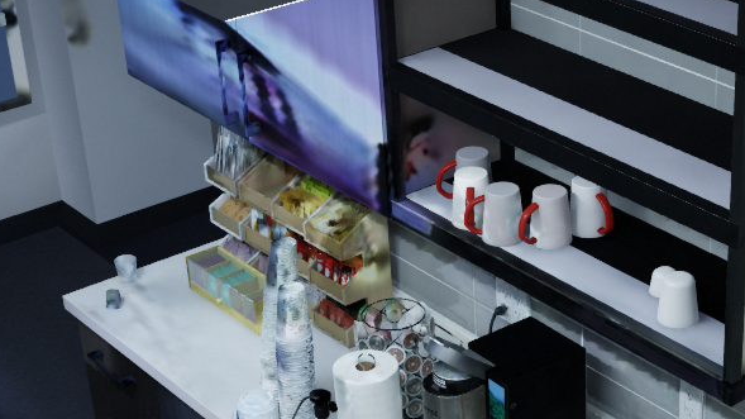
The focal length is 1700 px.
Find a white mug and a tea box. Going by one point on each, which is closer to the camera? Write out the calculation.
White mug: at (548, 222), depth ≈ 349.0 cm
Tea box: at (232, 285), depth ≈ 456.6 cm
Compare the depths: 349.0 < 456.6
Answer: white mug
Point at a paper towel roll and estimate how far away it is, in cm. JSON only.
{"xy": [368, 414], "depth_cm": 373.7}
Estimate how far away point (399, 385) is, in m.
3.775
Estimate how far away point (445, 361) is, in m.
3.668
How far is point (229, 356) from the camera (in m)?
4.436
